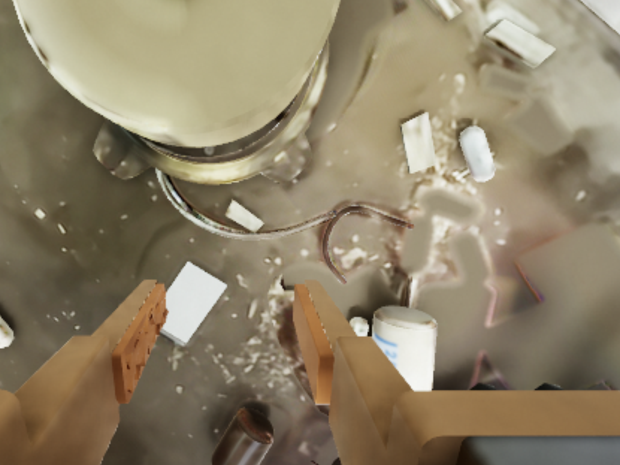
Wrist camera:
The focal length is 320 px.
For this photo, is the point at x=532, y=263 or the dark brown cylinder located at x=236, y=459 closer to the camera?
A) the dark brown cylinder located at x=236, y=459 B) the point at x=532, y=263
A
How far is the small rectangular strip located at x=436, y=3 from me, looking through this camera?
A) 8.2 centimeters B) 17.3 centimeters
B
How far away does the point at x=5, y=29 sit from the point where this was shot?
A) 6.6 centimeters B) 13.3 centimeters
B
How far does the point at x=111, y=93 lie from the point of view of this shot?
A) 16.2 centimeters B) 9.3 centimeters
B
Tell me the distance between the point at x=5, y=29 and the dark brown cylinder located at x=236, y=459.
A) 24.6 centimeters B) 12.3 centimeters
A
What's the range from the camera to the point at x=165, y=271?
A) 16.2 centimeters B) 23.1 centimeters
A
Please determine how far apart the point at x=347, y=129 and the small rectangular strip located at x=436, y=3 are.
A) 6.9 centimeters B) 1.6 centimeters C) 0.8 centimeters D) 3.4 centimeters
A
